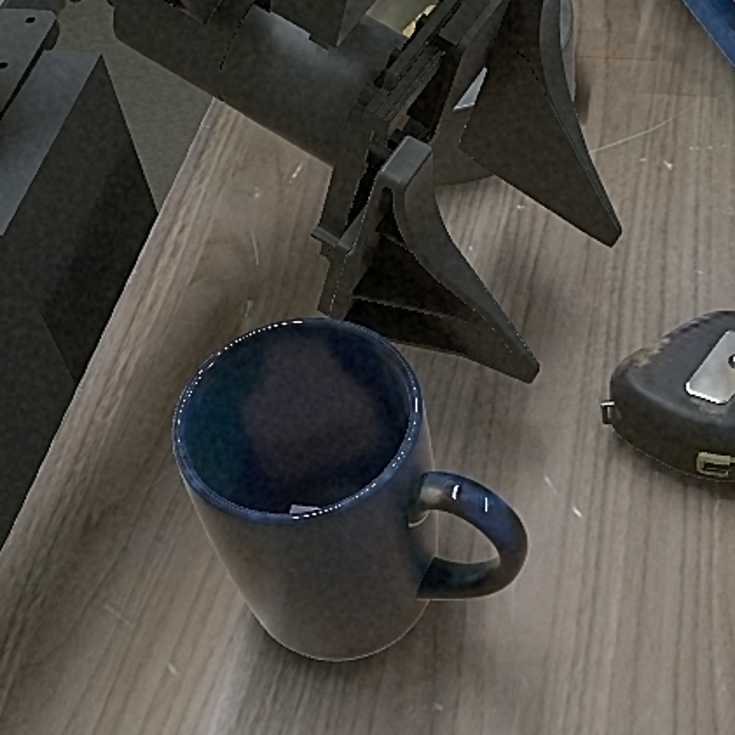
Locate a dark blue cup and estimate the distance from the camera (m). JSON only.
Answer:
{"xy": [339, 577], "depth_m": 0.435}

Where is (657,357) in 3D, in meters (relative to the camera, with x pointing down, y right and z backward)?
(-0.004, 0.112, -0.516)

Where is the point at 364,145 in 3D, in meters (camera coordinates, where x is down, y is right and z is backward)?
(-0.077, -0.001, -0.466)

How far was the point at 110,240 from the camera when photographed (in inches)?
30.77

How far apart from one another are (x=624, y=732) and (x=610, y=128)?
1.003 ft

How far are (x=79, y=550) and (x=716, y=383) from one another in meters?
0.257

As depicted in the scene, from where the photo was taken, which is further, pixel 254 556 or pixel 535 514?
pixel 535 514

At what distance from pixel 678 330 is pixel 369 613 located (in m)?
0.167

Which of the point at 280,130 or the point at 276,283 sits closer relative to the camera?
the point at 280,130

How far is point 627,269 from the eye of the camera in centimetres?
59.4

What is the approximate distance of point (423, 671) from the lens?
0.490 metres

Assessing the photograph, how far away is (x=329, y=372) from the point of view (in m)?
0.476

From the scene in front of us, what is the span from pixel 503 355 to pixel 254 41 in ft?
0.490

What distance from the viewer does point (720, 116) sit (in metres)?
0.646

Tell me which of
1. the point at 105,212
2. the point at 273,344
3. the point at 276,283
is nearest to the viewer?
the point at 273,344

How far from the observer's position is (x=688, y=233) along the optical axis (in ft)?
1.976

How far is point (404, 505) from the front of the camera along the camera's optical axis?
0.429m

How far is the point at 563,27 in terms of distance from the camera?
2.056 ft
